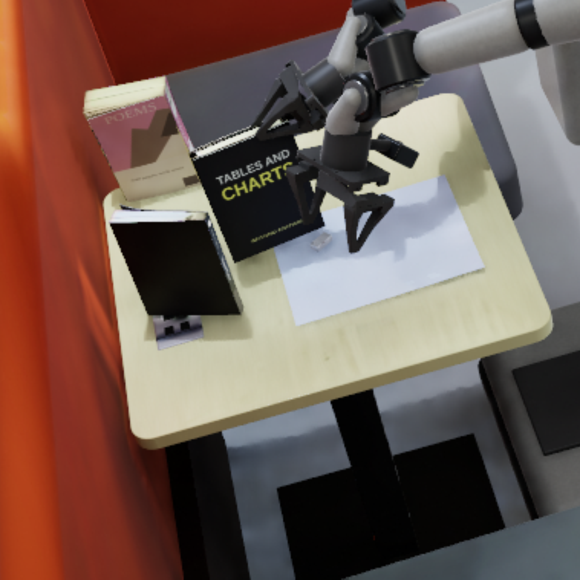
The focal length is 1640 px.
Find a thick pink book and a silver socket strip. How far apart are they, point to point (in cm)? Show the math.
Thick pink book: at (140, 127), depth ≈ 250.9 cm
Silver socket strip: at (187, 331), depth ≈ 237.2 cm
Offset across the image ≈ 31.1 cm
Depth offset = 250.9 - 237.2 = 13.7 cm
Distance = √(offset across the image² + depth offset²) = √(31.1² + 13.7²) = 34.0 cm
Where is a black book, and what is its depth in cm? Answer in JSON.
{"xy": [188, 277], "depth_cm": 233.3}
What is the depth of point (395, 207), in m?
2.453
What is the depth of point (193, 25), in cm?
329.6
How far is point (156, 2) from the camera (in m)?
3.252
